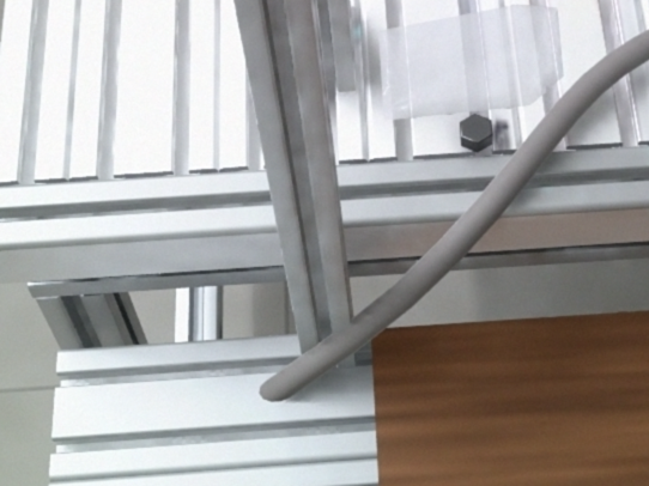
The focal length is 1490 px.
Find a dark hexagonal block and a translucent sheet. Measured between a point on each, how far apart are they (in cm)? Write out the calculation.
Dark hexagonal block: pixel (483, 132), depth ~ 80.0 cm
Translucent sheet: pixel (521, 68), depth ~ 82.2 cm
Offset across the image ~ 4.2 cm
Depth offset = 82.2 - 80.0 = 2.2 cm
Distance = sqrt(offset across the image**2 + depth offset**2) = sqrt(4.2**2 + 2.2**2) = 4.7 cm
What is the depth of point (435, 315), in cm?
159.4
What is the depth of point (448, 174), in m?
0.798
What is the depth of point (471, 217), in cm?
77.7
